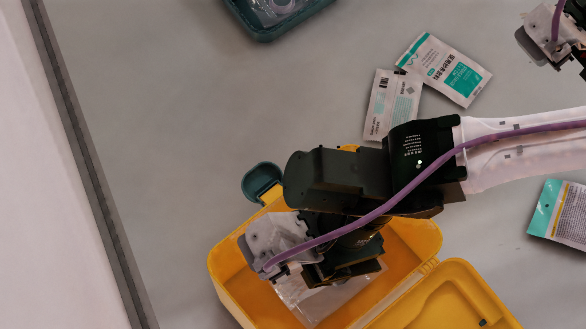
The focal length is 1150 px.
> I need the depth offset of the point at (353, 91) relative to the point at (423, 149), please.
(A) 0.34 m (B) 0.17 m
A
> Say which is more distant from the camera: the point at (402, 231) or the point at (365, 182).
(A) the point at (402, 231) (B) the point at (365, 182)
A
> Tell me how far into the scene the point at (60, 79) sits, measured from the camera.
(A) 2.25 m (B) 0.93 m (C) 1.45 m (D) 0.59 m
C
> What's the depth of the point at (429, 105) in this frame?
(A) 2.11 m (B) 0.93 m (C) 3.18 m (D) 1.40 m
D
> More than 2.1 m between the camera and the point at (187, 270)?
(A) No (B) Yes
A
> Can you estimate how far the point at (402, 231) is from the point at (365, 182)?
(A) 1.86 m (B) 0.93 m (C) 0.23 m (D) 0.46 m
C
